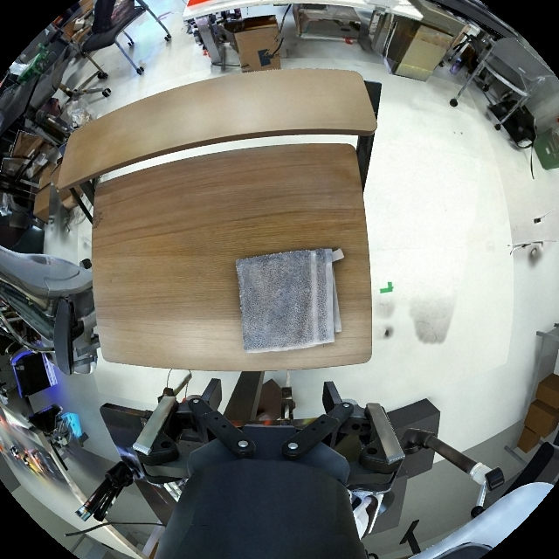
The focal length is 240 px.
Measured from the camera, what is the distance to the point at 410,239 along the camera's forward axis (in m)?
1.111

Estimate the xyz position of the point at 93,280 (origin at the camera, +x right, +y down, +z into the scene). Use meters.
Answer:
(-0.450, 0.003, 0.452)

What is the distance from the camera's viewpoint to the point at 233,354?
442mm

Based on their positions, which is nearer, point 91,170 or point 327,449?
point 327,449

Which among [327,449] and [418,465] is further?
[418,465]

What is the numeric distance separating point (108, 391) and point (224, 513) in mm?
1803

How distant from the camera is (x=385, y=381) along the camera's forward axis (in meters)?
1.141

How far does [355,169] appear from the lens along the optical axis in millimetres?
423

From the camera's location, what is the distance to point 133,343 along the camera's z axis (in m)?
0.451

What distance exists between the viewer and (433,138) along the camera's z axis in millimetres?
1079

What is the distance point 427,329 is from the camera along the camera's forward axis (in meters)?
1.122

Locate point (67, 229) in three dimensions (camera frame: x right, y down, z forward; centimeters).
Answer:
(-152.0, -36.0, 119.2)

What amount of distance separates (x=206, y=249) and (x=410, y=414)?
1332mm

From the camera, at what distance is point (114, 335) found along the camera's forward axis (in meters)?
0.453

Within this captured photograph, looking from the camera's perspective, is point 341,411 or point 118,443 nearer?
point 341,411

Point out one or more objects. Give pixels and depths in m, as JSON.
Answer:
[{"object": "gray towel", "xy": [302, 287], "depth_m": 0.406}]

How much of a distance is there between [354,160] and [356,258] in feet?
0.667

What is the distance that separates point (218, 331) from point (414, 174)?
1.298 m
